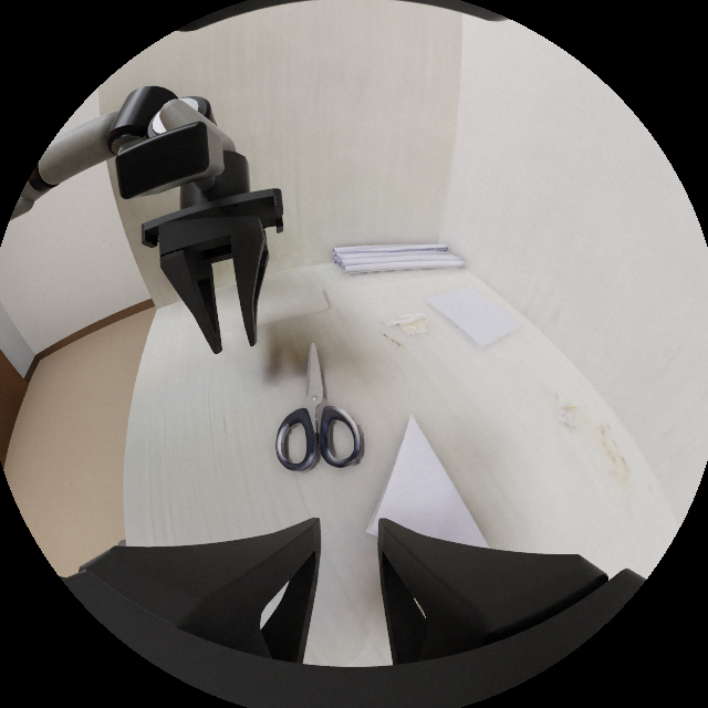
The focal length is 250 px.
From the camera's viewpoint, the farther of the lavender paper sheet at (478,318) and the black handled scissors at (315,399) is the lavender paper sheet.
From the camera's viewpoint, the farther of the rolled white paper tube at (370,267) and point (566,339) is the rolled white paper tube at (370,267).
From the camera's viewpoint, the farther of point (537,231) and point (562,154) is point (537,231).
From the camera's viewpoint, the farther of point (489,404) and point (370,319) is point (370,319).
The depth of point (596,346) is 207 mm.
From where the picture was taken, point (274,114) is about 198 mm away.
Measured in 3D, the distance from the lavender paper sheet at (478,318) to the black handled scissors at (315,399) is 226 mm.
